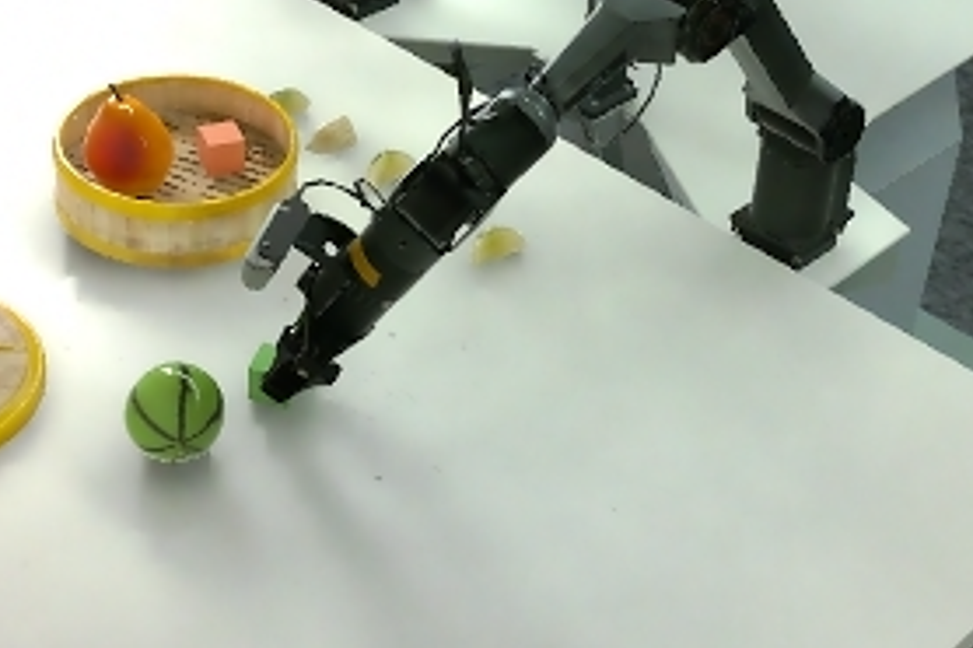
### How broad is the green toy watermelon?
0.07 m

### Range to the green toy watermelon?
1.48 m

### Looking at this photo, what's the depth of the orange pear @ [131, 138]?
1.73 m

